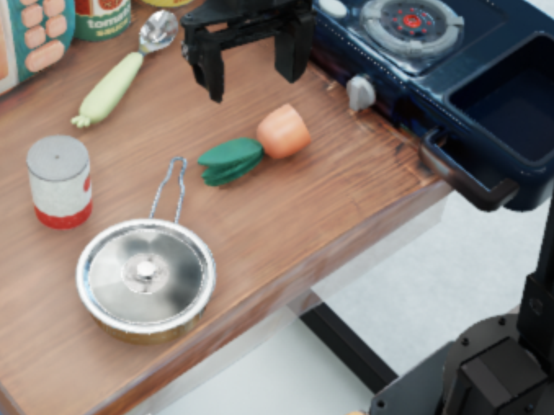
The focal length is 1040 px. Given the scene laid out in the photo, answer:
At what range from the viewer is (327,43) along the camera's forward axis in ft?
2.937

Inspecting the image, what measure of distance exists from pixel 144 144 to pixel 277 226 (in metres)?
0.134

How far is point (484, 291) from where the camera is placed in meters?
1.637

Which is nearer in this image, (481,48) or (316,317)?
(481,48)

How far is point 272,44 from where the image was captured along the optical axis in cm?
93.8

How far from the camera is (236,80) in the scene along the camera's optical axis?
90.5cm

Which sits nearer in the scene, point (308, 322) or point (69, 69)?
point (69, 69)

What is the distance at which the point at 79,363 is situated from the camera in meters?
0.718

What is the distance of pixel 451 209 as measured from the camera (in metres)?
1.737

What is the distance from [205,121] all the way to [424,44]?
19.6cm

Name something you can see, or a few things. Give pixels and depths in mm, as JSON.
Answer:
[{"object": "stove knob", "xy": [353, 89], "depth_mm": 873}, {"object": "silver lid", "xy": [142, 270], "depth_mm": 727}, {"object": "green handled spoon", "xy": [100, 105], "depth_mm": 851}]

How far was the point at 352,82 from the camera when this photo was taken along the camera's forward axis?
0.880 m

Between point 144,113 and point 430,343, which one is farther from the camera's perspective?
point 430,343

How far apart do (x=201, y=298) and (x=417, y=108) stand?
257 mm

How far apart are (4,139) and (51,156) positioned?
0.105 meters

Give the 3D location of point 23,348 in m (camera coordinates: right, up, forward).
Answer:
(-0.177, -0.099, 0.722)

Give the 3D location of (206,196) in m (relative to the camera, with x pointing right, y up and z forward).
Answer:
(-0.056, 0.008, 0.821)

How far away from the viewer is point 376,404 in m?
0.672
